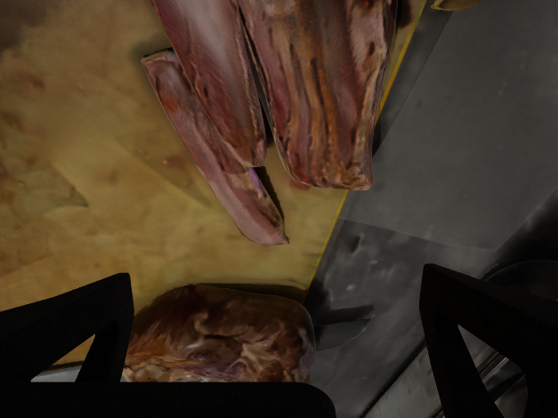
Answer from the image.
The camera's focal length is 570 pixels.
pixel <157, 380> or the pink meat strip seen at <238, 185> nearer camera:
The pink meat strip seen at <238, 185>.
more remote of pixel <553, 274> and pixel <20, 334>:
Pixel <553, 274>.
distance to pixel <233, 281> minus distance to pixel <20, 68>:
11 cm.
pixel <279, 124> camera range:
32 cm.
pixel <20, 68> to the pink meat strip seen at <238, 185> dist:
14 cm.
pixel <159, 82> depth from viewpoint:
31 cm.
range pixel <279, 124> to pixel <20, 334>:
24 cm.
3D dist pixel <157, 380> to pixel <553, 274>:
30 cm.
